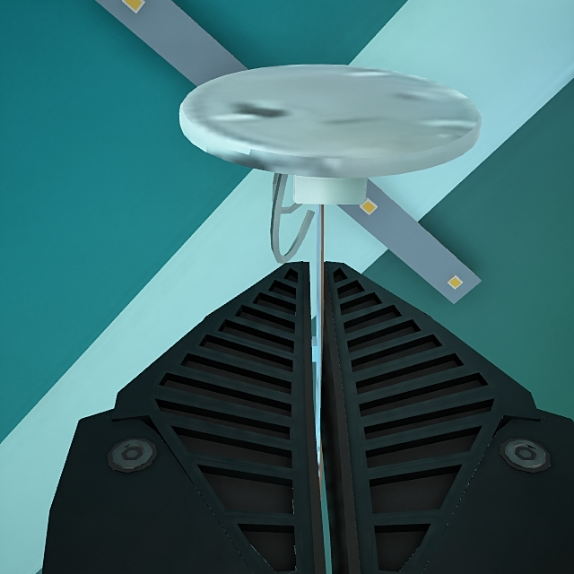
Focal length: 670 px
nearest to cam (the led strip at x=305, y=116|pixel x=376, y=186) - the led strip at x=305, y=116
pixel x=199, y=79 depth value - 13.9 cm
further back: pixel x=337, y=364 or pixel x=471, y=552 - pixel x=337, y=364
pixel x=426, y=415 depth - 8.4 cm
pixel x=308, y=198 observed depth - 9.1 cm
